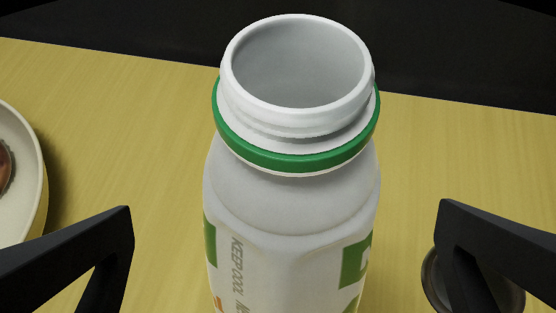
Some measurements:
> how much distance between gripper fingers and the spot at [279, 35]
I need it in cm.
5.2 cm
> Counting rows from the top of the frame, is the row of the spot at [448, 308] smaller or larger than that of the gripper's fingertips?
Larger
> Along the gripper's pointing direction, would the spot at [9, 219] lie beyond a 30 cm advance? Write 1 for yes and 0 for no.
0
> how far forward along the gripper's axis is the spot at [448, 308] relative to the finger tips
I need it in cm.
8.8 cm
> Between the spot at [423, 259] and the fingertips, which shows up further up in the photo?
The fingertips
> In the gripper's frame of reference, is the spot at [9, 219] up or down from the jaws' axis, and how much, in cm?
Down 9.3 cm
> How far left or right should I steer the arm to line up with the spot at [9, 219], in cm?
Left 17.2 cm
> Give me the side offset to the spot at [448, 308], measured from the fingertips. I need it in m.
Right 0.095 m
